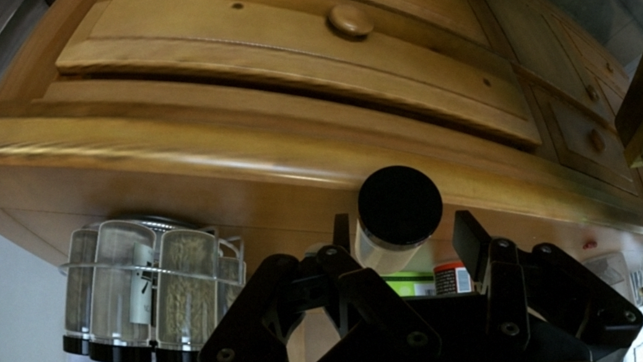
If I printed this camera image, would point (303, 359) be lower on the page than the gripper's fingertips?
Yes.
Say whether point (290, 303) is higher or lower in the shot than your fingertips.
Point (290, 303) is lower in the shot.
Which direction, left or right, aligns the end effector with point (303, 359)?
Left, as far as I can tell.
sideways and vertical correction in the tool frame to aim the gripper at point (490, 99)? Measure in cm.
Shift 13.4 centimeters right and 6.2 centimeters up.
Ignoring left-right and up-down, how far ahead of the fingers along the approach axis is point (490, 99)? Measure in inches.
About 7.9 inches along the axis.
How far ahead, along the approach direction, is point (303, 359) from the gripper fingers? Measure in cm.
About 21.7 centimeters, forward only.
